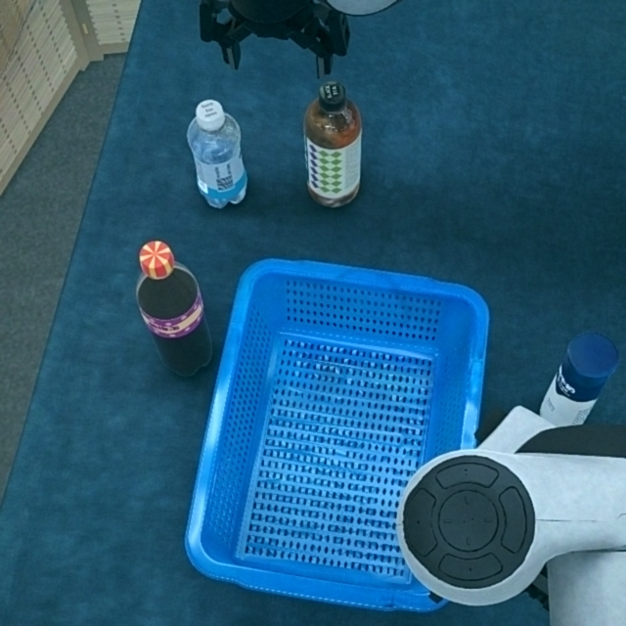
- The spot at (x=478, y=315) is how far from the camera?
Options: 113.7 cm | 54.8 cm
- 113.7 cm
- how far away is the brown tea bottle located at (x=342, y=145) from the clear water bottle located at (x=214, y=163)
Options: 22.6 cm | 15.0 cm
- 15.0 cm
- The blue basket located at (x=357, y=587) is less than 40 cm from camera, true?
Options: No | Yes
- No
- What distance separates the brown tea bottle located at (x=342, y=145) from the camera?
Options: 1212.2 cm | 258.6 cm | 559.9 cm | 119.4 cm
- 119.4 cm
- Tell me how far it is between the blue basket located at (x=357, y=587) and the cola bottle located at (x=175, y=309).
Options: 21.7 cm | 32.2 cm
- 32.2 cm
- Which is nearest the camera out of the cola bottle located at (x=175, y=309) and the clear water bottle located at (x=214, y=163)?
Options: the clear water bottle | the cola bottle
- the cola bottle
- Quick one: depth of the spot at (x=331, y=390)?
Options: 57.0 cm | 121.5 cm
- 121.5 cm
